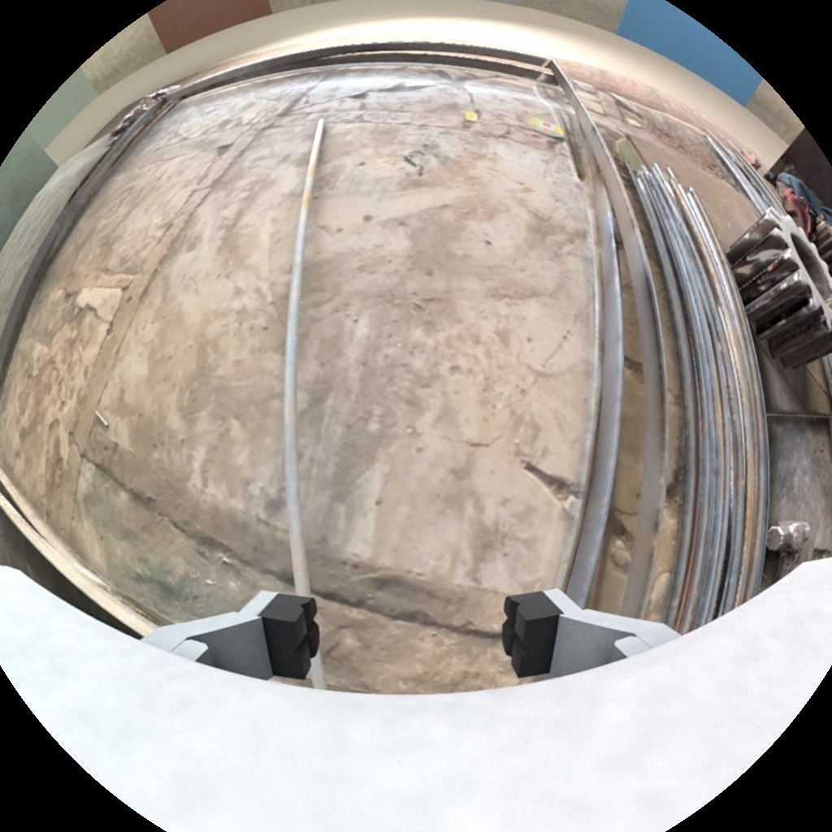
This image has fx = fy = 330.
Okay so which is closer to the fingers, the surface at x=706, y=369 or the long grey rod seen at x=295, y=283? Answer in a sentence.
Out of the surface at x=706, y=369 and the long grey rod seen at x=295, y=283, the TCP is closer to the long grey rod seen at x=295, y=283.
Which way must you shift to be aligned with the surface at x=608, y=342: left or right? Answer in a sentence.
Measured against the claw, the surface at x=608, y=342 lies right.
what depth is the surface at x=608, y=342 at
Answer in a sentence.
Seen from the camera, the surface at x=608, y=342 lies at a depth of 298 mm.
Estimate the left/right move needed to align the gripper with the surface at x=289, y=509. Answer in a sentence.
Compared with the fingertips, the surface at x=289, y=509 sits off to the side by 91 mm left.
What's the remaining forward stroke to the surface at x=289, y=509? Answer in a sentence.
Depth-wise, along the approach, the surface at x=289, y=509 lies in front of the fingers by 157 mm.
From the gripper's perspective, how far above or below its aim is the surface at x=608, y=342? Answer in a sentence.
In the end effector frame, the vertical misalignment between the approach axis and the surface at x=608, y=342 is 150 mm up.
